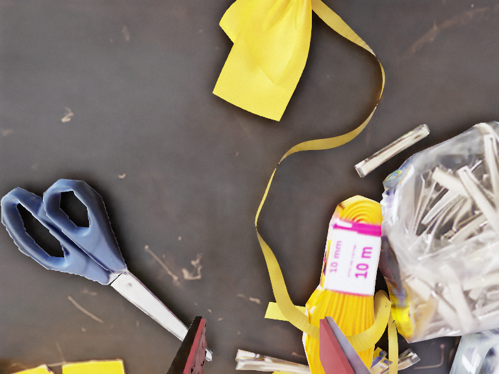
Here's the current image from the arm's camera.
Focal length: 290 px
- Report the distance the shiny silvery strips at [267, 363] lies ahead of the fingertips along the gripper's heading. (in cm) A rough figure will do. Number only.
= 3
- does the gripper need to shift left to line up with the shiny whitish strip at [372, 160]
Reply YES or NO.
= NO.
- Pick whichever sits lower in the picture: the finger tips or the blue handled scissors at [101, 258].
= The finger tips.
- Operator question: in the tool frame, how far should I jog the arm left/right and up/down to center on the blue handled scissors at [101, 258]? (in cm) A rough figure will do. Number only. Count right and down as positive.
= (-9, -4)
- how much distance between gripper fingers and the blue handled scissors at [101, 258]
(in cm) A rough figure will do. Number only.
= 10
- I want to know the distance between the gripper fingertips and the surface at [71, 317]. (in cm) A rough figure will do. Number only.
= 12
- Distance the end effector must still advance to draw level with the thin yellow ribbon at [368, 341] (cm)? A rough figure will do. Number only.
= 2
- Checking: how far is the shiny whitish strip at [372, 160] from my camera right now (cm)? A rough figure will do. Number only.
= 16
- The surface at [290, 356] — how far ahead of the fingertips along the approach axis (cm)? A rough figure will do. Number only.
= 4
